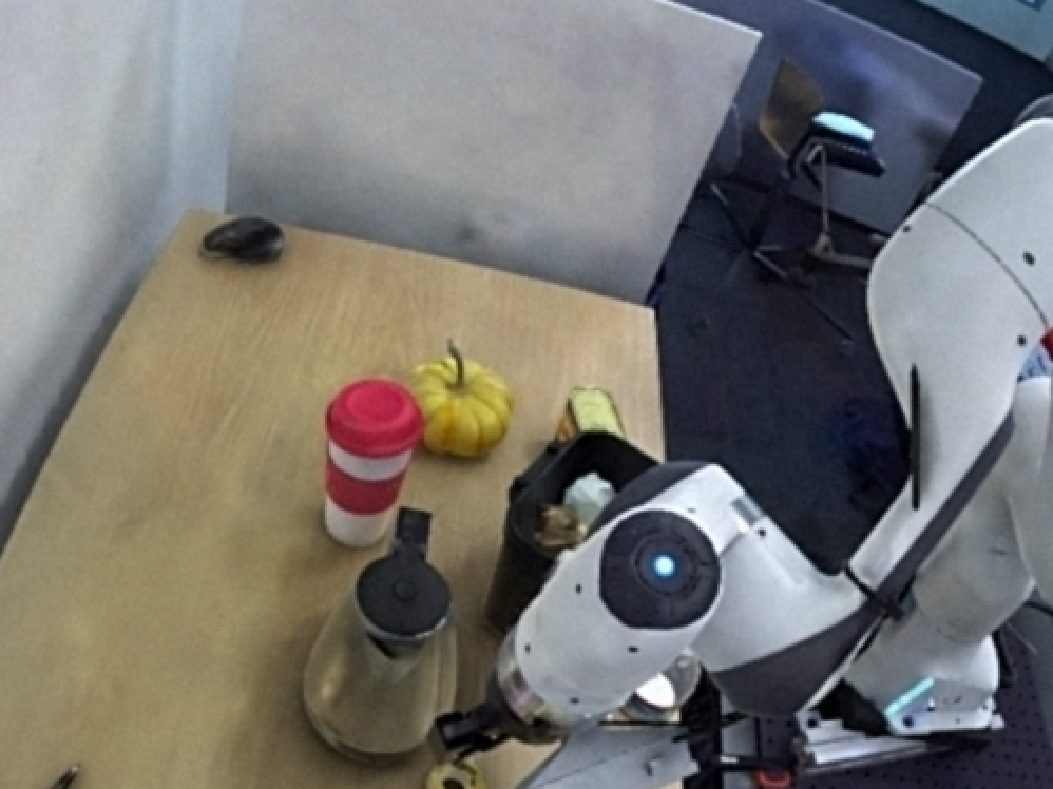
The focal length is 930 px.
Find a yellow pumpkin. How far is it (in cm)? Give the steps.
Pixel: (461, 393)
Edge pixels: (417, 367), (495, 445)
Apparent size = √((495 - 417)² + (445 - 367)²) = 110 px
Physical size ≈ 13.7 cm
Distance = focal length × physical size / apparent size = 930 × 13.7 / 110 = 115.8 cm
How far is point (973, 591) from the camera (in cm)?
84.7
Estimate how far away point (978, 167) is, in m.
0.478
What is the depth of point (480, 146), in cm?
131.4
